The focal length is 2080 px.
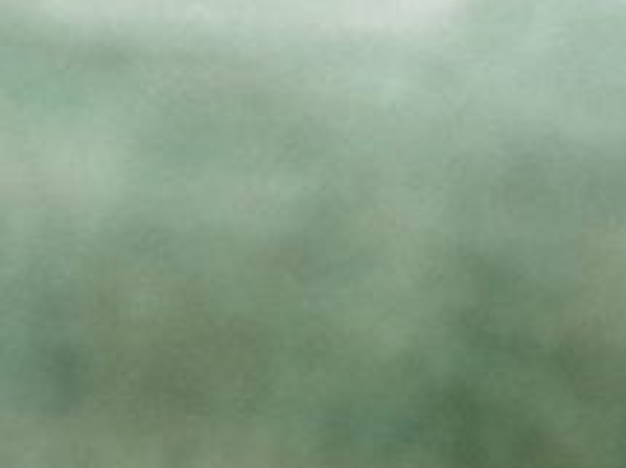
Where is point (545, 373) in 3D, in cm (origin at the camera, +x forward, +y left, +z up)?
(4.7, -0.5, -0.3)

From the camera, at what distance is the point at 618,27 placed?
4.7 centimetres

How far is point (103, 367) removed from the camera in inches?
1.80

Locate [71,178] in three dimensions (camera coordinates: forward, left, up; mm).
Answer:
(47, 5, 1)

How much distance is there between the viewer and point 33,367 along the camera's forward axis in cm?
4.6

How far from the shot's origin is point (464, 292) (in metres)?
0.048

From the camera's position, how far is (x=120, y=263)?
47 mm

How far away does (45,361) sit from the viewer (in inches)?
1.80

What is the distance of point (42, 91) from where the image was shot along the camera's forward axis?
0.154 ft

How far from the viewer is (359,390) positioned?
4.7cm

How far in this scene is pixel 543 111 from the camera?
4.7cm

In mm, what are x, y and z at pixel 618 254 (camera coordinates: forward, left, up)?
(48, -7, 0)
